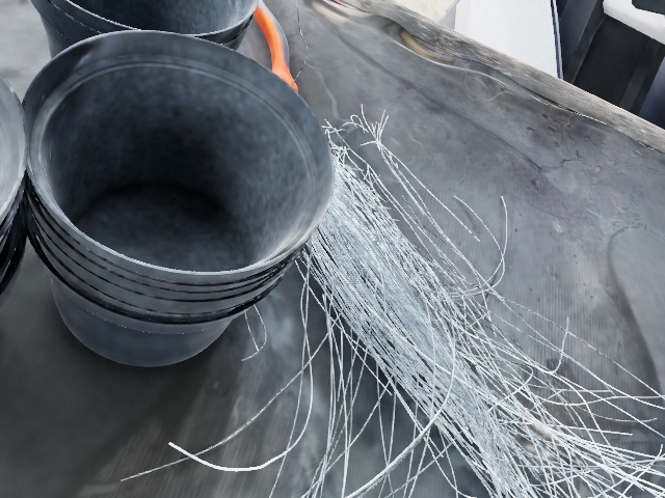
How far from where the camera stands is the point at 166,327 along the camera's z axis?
313mm

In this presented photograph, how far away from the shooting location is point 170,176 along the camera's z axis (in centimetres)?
40.3

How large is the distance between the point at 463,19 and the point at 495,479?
868 mm

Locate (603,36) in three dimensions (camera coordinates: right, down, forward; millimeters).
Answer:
(478, -375, 1106)

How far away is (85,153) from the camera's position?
0.35 metres

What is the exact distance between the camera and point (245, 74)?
13.92 inches

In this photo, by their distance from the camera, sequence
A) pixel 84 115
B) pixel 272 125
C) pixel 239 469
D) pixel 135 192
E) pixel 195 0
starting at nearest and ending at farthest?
pixel 239 469 → pixel 84 115 → pixel 272 125 → pixel 135 192 → pixel 195 0

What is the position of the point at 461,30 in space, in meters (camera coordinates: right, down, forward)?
(0.219, -0.371, 1.064)

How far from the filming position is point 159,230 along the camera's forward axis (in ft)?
1.27

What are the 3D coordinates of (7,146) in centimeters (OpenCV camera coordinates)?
(-13.8, -4.3, 26.9)

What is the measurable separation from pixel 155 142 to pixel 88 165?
4.2 cm

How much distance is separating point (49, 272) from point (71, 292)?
0.02m

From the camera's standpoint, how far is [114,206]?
0.39 meters

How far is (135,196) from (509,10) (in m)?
0.89

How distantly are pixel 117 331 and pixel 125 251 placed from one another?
2.12 inches

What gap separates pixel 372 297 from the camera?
44.0 cm

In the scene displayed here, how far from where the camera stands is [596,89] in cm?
112.7

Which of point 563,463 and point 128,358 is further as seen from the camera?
point 563,463

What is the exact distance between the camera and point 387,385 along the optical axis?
43.5 cm

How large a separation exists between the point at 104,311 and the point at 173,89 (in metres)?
0.13

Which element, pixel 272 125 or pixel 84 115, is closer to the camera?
pixel 84 115

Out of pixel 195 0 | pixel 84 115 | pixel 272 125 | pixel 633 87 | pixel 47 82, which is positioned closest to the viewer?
pixel 47 82

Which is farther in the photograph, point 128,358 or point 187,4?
point 187,4
